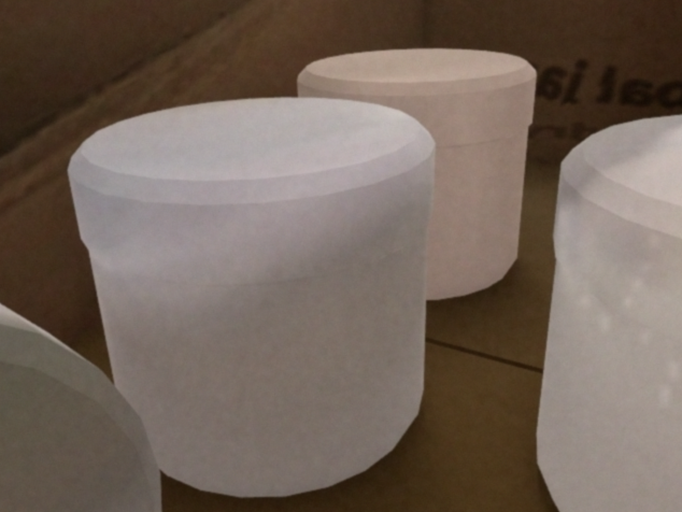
The white jar at x=189, y=379 is at a depth of 12.2 centimeters.
Between the spot at pixel x=536, y=285 and the spot at pixel x=401, y=180, the greater distance from the camera belongs to the spot at pixel x=536, y=285.
The distance from the camera to the spot at pixel x=40, y=369 is 6.8 centimeters.
